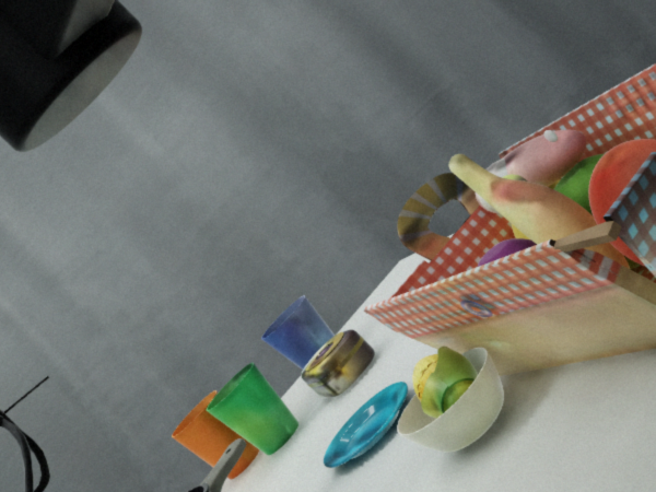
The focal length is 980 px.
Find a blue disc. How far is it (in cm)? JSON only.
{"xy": [372, 422], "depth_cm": 85.9}
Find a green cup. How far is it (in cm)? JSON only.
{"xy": [262, 426], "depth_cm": 105.1}
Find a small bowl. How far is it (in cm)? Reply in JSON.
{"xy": [478, 418], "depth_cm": 63.0}
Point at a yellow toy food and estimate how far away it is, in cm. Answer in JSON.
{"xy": [516, 199], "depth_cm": 61.8}
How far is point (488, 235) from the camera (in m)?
0.735
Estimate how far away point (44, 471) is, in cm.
55.5
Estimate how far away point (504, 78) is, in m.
1.862
